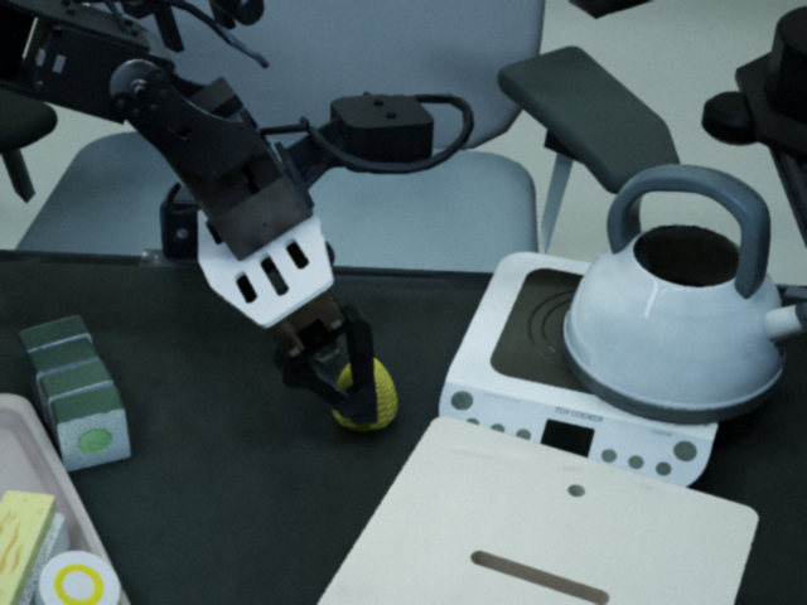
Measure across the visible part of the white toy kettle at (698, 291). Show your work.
True size ≈ 13.7 cm
Endpoints: (646, 418), (744, 182)
Apparent size = √((744 − 646)² + (418 − 182)²) = 256 px
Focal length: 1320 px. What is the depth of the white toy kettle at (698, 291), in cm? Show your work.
Depth = focal length × true size / apparent size = 1320 × 13.7 / 256 = 70.6 cm
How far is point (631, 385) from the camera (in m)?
0.717
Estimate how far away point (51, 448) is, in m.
0.728
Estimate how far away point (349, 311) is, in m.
0.686
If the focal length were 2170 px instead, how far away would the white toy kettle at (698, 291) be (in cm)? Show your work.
Depth = focal length × true size / apparent size = 2170 × 13.7 / 256 = 116.1 cm
